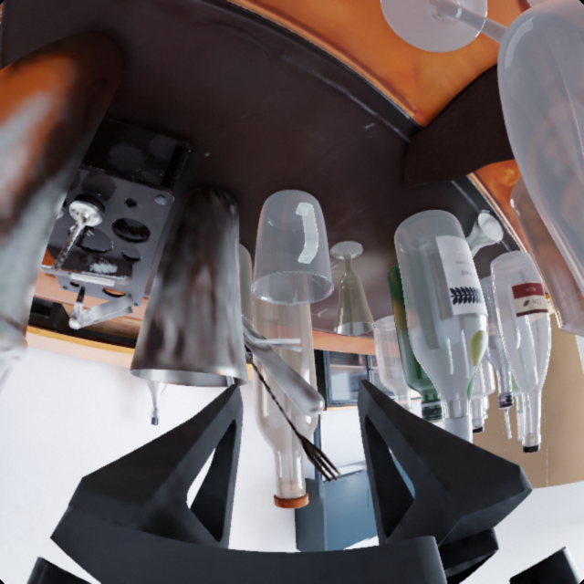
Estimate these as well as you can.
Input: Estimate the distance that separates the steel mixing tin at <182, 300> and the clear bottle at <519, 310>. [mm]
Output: Approx. 407 mm.
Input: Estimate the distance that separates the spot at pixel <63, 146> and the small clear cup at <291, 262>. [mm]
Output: Approx. 168 mm.
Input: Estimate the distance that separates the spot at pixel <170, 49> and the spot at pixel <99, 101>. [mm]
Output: Approx. 65 mm.
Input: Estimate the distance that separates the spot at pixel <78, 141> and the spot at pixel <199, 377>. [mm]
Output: Approx. 210 mm.
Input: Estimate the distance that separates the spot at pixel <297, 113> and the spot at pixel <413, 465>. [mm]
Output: Approx. 212 mm.
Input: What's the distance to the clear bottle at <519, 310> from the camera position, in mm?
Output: Approx. 301 mm.
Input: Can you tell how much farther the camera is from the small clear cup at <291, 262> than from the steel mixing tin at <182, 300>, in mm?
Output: Approx. 31 mm.
